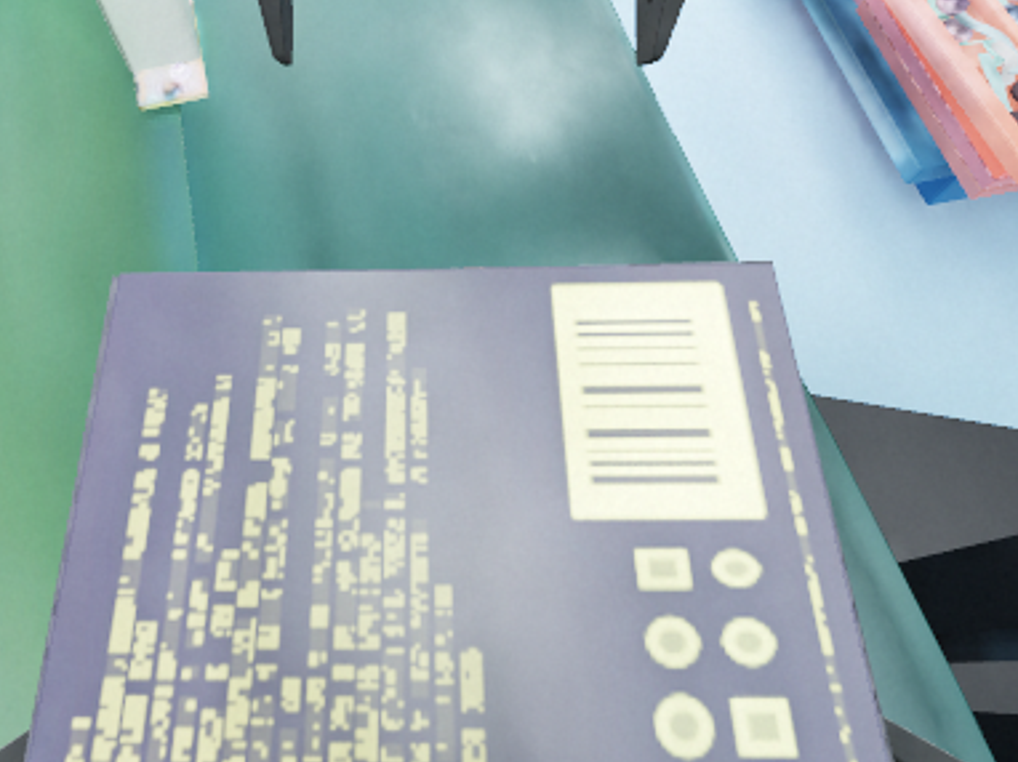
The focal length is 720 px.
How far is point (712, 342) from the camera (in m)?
0.093
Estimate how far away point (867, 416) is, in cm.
78.3
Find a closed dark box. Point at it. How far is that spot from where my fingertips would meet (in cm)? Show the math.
Where the fingertips would meet: at (444, 702), depth ≈ 11.0 cm
Closed dark box: at (377, 755), depth ≈ 7.5 cm
Ahead = object depth - fingertip depth = 7.5 - 11.0 = -3.5 cm
Right of the fingertips ≈ -0.9 cm
Down from the fingertips ≈ -0.9 cm
Distance = √(ahead² + right² + down²) = √((-3.5)² + (-0.9)² + (-0.9)²) = 3.7 cm
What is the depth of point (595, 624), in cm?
8.0
